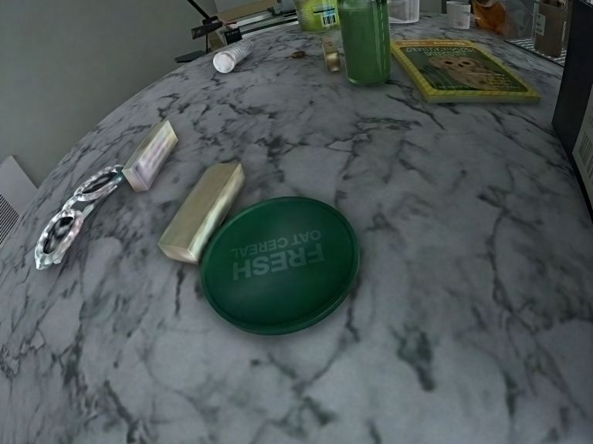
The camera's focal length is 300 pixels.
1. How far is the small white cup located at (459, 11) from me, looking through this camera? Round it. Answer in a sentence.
The depth is 38 cm.
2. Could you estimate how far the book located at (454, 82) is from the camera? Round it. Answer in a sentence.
It's roughly 24 cm from the lens.
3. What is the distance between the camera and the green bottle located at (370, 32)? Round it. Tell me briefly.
23 cm.
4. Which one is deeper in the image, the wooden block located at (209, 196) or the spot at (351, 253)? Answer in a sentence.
The wooden block located at (209, 196) is more distant.
